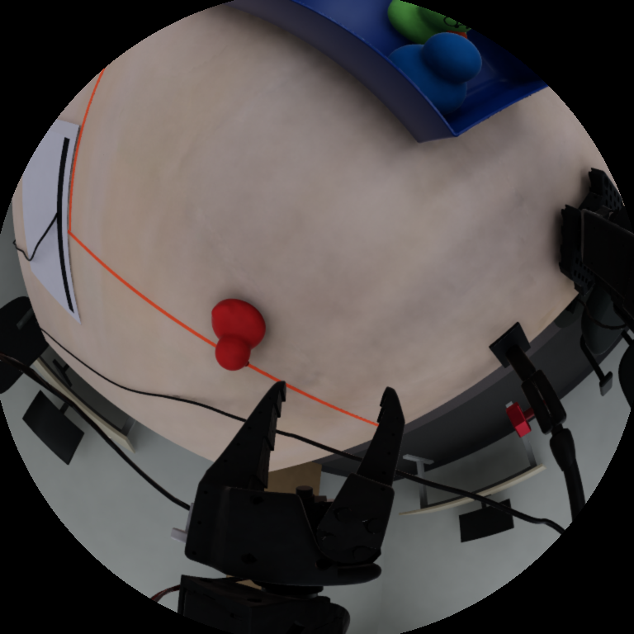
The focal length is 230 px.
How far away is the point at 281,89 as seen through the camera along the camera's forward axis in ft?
0.258

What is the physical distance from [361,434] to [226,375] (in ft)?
0.651

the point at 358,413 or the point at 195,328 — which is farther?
the point at 358,413

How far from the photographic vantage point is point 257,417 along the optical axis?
97 millimetres

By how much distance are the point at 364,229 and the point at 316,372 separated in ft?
0.446

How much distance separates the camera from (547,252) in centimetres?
10.8

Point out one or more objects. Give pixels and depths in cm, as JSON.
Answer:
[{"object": "red duck", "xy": [237, 324], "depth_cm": 15.5}]

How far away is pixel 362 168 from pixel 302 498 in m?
0.207

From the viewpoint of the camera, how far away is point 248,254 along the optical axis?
0.144 m

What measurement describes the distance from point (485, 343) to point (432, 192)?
0.145 metres

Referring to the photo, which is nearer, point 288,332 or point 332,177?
point 332,177

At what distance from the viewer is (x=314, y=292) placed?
15.7cm

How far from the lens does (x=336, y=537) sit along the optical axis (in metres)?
0.042

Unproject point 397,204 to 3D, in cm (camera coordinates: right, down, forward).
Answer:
(4.7, -6.6, 11.5)

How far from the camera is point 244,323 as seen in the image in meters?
0.157

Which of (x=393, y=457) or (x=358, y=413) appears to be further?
(x=358, y=413)

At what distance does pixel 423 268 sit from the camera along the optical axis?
137mm

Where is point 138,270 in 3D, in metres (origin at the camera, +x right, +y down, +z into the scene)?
(-0.163, -0.043, 0.158)
